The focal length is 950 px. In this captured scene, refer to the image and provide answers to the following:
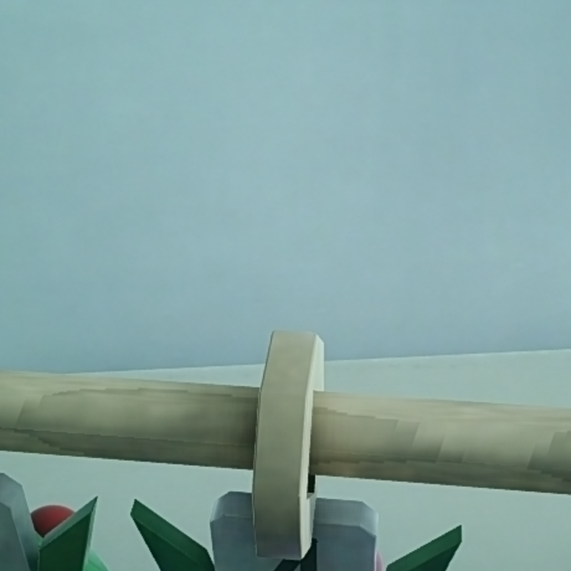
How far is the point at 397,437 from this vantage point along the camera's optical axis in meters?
0.10

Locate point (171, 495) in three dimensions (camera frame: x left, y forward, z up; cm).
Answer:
(3.7, 30.6, -6.8)

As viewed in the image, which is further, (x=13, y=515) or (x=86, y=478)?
(x=86, y=478)

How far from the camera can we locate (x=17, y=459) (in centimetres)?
32.1

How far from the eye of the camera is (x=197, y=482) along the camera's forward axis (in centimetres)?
31.1

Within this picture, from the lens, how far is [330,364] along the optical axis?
13.99 inches

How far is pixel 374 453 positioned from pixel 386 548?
0.653 feet

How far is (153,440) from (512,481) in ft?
0.12

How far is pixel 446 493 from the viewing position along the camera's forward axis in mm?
304

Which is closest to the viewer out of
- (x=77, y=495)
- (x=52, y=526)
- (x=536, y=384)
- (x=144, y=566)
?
(x=52, y=526)

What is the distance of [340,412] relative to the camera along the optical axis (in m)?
0.10

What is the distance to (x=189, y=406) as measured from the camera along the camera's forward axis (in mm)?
102

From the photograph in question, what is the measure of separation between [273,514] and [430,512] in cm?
21.3

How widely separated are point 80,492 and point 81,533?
0.650 ft

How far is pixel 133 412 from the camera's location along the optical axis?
0.10 meters

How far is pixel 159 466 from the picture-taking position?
12.48 inches

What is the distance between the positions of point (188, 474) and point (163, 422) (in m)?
0.22

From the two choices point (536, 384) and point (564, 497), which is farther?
point (536, 384)

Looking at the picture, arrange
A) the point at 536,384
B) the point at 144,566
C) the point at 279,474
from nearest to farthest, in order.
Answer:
the point at 279,474 < the point at 144,566 < the point at 536,384

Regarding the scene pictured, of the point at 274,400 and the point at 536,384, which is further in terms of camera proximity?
the point at 536,384

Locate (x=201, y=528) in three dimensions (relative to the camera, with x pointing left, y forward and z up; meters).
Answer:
(0.026, 0.296, -0.075)

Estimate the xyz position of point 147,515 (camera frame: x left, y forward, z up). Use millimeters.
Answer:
(17, 117, -28)

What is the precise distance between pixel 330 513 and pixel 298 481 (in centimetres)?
2.0
